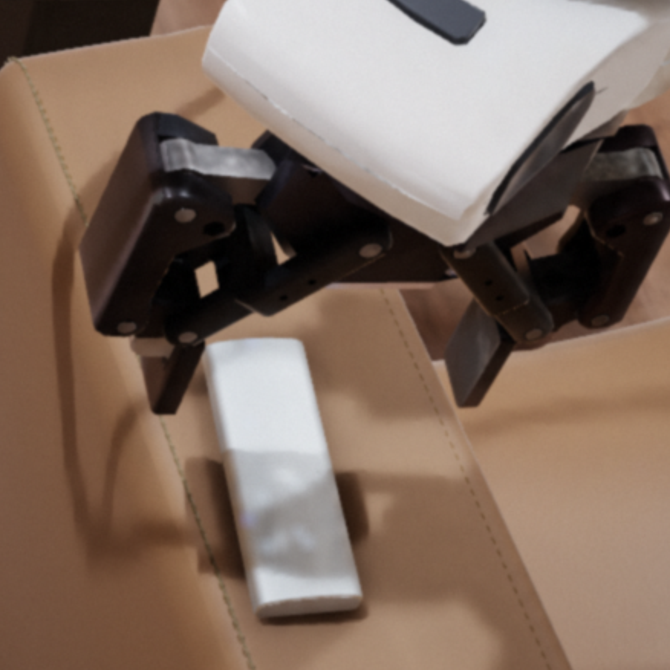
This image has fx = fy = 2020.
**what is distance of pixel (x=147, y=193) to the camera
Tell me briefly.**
Somewhere near 18.7 inches.

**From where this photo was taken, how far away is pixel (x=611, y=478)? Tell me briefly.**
36.3 inches from the camera.

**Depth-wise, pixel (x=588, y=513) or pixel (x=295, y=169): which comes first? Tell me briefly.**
Pixel (x=295, y=169) is nearer.

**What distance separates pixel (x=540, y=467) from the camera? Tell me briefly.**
It's 36.2 inches away.

